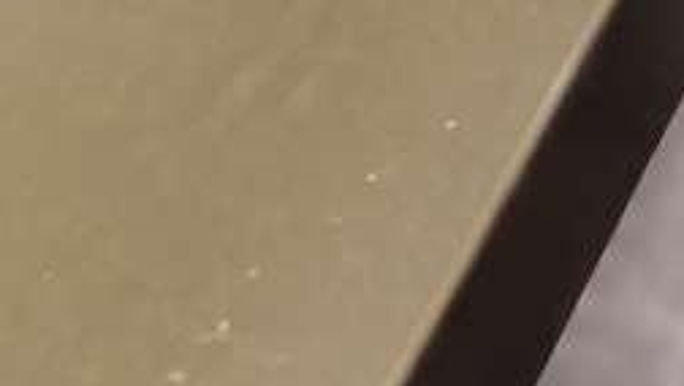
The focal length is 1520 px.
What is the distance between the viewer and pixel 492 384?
25.1 cm

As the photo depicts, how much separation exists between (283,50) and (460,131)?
0.045 metres

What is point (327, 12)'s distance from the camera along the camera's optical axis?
0.286 m

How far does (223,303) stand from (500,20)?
71mm

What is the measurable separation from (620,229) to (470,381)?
73 millimetres

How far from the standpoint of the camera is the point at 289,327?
239 millimetres

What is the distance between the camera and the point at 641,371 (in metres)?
0.327

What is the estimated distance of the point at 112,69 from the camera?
29.7cm

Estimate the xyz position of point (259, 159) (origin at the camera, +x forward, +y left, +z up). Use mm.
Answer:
(267, 14, 6)

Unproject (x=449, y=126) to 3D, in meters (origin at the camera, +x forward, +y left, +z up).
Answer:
(0.256, -0.018, 0.011)

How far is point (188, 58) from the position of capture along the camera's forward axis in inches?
11.48

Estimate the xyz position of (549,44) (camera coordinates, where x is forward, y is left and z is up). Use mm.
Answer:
(260, -36, 25)

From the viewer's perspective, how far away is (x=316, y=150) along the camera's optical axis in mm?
263

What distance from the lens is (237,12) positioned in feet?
0.970

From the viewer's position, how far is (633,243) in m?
0.311
